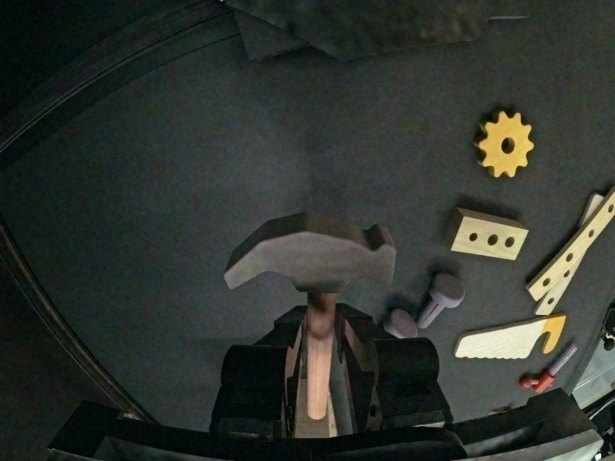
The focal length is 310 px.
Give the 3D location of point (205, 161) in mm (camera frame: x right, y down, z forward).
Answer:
(-74, -50, 214)

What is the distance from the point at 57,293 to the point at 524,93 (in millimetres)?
504

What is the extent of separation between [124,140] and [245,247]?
0.16 meters

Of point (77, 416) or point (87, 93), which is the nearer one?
point (77, 416)

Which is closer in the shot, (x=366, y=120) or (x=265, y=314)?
(x=366, y=120)

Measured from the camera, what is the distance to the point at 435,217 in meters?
0.23

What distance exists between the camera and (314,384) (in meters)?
0.17

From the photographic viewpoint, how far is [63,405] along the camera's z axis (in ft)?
0.86

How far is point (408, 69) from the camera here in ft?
0.60

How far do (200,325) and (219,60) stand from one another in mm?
239

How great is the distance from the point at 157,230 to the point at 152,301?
0.08 m

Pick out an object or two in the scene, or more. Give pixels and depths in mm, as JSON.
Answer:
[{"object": "yellow gear", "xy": [495, 158], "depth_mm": 199}, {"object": "toy hammer", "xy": [326, 255], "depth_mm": 123}, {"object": "toy saw", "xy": [493, 343], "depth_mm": 297}, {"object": "grey nail", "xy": [439, 292], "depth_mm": 234}, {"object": "pale block", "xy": [460, 232], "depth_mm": 218}, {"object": "red screw", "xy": [546, 380], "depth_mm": 329}]

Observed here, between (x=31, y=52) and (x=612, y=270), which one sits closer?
(x=31, y=52)

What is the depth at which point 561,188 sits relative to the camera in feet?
0.71

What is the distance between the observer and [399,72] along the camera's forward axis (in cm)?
18.4

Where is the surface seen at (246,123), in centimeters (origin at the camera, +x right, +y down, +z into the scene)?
(-4.2, -7.3, 20.1)

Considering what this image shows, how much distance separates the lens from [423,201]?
0.23 metres

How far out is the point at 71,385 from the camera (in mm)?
290
